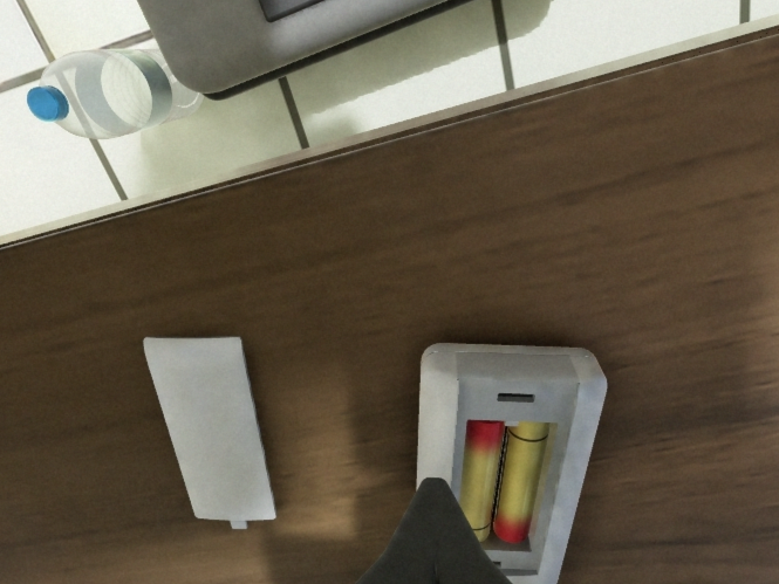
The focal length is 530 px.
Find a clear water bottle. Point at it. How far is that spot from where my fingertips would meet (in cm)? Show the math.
Where the fingertips would meet: pixel (433, 500), depth ≈ 11.4 cm
Clear water bottle: pixel (102, 98), depth ≈ 54.4 cm
Forward = object depth − fingertip depth = 54.4 − 11.4 = 43.0 cm
Right of the fingertips ≈ -31.2 cm
Down from the fingertips ≈ -29.6 cm
Distance = √(forward² + right² + down²) = √(43.0² + (-31.2)² + (-29.6)²) = 60.8 cm
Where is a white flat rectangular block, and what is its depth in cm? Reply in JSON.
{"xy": [212, 370], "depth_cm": 14.3}
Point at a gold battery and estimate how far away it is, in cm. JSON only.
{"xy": [511, 516], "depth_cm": 14.6}
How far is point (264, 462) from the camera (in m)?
0.16
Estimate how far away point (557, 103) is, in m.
0.11
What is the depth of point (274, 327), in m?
0.14
